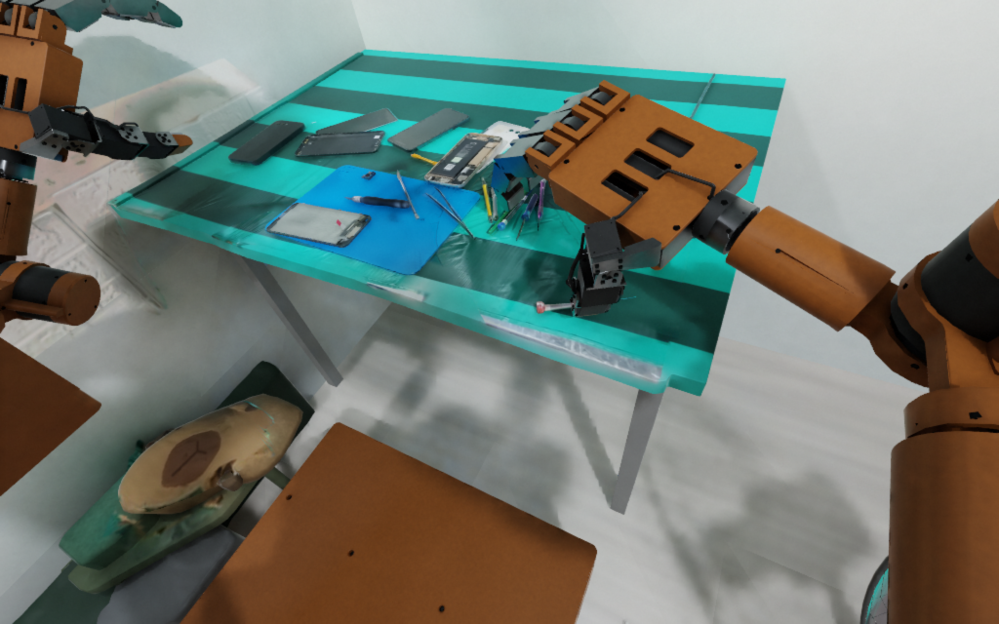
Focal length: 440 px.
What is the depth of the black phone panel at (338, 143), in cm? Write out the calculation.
True size ≈ 16.1 cm
Endpoints: (299, 145), (382, 141)
Size in pixels = √((382 - 299)² + (145 - 141)²) = 83 px
Distance = focal length · true size / size in pixels = 440 · 16.1 / 83 = 85.3 cm
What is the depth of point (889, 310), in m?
0.284
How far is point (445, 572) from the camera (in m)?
0.736
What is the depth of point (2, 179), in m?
0.509
